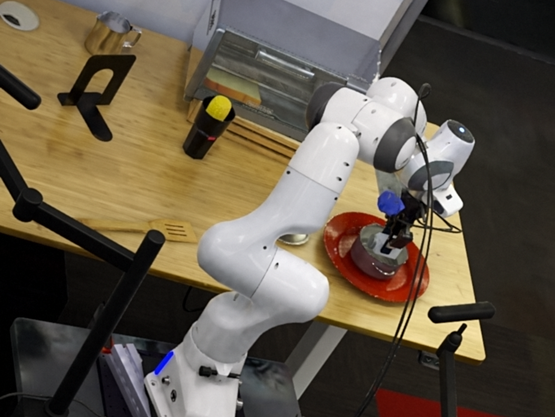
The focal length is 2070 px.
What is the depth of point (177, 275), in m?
4.14
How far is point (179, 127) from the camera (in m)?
4.47
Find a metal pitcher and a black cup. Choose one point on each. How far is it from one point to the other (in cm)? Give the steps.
Metal pitcher: pixel (117, 30), depth ≈ 452.7 cm
Black cup: pixel (192, 144), depth ≈ 439.2 cm
Offset in the image plane ≈ 31.2 cm
Depth offset = 452.7 - 439.2 = 13.5 cm
Distance = sqrt(offset in the image plane^2 + depth offset^2) = sqrt(31.2^2 + 13.5^2) = 34.0 cm
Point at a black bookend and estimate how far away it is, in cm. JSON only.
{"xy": [96, 65], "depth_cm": 427.0}
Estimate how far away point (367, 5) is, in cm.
474.9
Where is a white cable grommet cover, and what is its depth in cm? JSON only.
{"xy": [27, 15], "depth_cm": 447.4}
